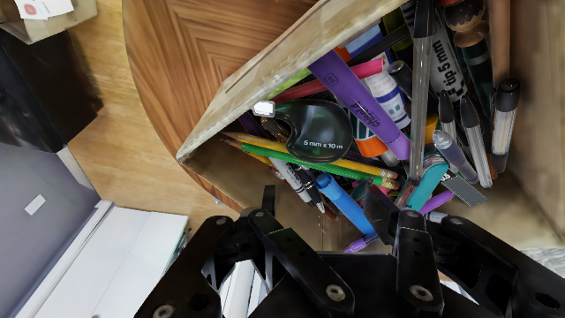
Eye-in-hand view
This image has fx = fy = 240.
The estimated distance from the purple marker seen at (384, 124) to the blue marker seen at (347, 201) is 9.4 centimetres.
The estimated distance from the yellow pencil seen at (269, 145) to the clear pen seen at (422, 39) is 12.2 centimetres.
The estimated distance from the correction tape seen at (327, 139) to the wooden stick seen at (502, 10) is 11.3 centimetres.
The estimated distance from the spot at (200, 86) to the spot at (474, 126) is 23.4 centimetres.
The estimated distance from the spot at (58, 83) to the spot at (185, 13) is 139.8 centimetres.
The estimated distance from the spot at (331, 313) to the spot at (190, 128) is 26.9 centimetres.
